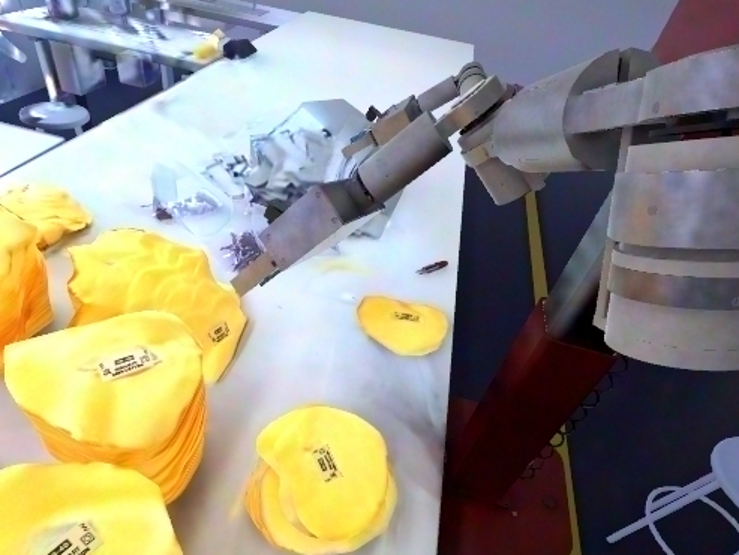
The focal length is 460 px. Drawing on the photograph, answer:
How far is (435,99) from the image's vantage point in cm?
109.6

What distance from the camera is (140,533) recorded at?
332 millimetres

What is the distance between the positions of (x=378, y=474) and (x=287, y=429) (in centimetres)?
13.9

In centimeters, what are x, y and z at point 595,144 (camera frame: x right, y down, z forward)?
(12.2, -6.7, 28.9)

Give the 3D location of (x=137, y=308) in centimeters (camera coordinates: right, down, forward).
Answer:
(-38.0, 5.8, 69.4)

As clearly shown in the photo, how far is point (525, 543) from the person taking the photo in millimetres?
1048

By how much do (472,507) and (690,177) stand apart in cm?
111.1

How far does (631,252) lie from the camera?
22.2cm

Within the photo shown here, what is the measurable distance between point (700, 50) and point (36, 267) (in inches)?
37.13

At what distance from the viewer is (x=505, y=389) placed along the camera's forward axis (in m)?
0.955

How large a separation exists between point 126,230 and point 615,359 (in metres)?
0.912

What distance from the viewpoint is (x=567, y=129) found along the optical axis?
284 millimetres

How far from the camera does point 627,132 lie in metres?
0.257

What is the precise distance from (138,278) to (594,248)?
0.736 meters

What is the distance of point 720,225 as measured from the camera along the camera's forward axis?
192 millimetres

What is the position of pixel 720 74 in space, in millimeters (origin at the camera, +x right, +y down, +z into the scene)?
(120, -66, 191)

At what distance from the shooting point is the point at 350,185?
0.483 m

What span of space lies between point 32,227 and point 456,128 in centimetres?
67.1

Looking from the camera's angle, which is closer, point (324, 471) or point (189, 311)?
point (324, 471)
